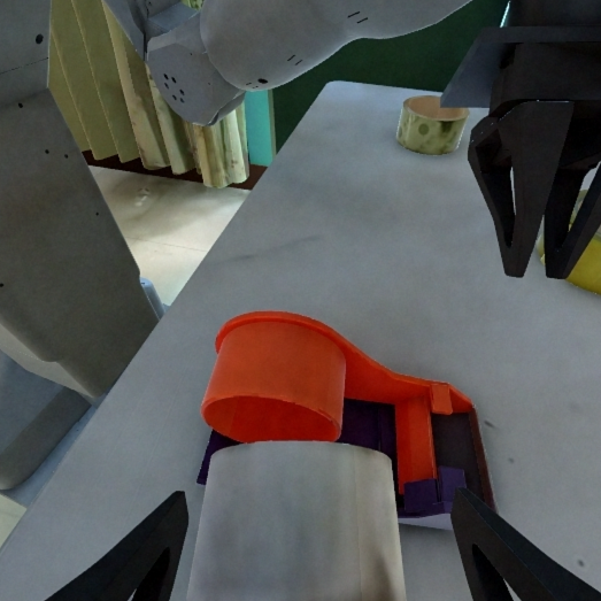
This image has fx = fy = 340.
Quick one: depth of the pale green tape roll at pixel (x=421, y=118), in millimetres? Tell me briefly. Estimated at 442 mm.
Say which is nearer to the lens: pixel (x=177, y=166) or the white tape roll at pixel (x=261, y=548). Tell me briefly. It's the white tape roll at pixel (x=261, y=548).
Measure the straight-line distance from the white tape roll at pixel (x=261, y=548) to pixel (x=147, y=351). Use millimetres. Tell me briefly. Around 188 mm, point to point.
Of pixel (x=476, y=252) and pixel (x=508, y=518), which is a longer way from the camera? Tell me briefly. Pixel (x=476, y=252) sits farther back.
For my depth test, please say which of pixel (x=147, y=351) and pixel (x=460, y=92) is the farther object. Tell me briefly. Pixel (x=147, y=351) is further.
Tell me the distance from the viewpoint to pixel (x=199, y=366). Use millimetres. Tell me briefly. About 255 mm.
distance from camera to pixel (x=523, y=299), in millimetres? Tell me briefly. Around 295 mm.
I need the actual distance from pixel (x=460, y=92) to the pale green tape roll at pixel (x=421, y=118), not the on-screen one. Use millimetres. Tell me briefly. About 299 mm.
